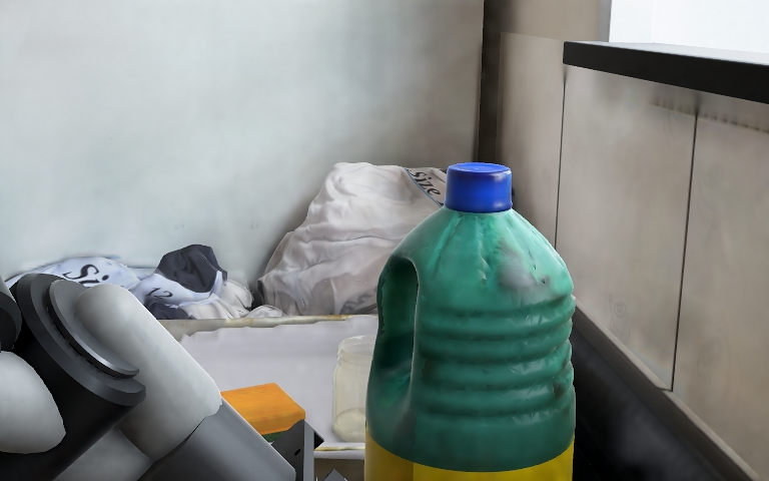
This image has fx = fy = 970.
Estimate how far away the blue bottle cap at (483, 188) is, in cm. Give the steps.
True size ~ 3.2 cm
Opposite edges: (445, 188), (510, 188)
Size in pixels = 510 - 445 = 65 px
Depth = focal length * true size / size in pixels = 970 * 3.2 / 65 = 47.8 cm
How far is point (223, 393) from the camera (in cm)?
83.9
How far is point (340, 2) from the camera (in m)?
1.13
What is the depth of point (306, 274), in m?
1.08
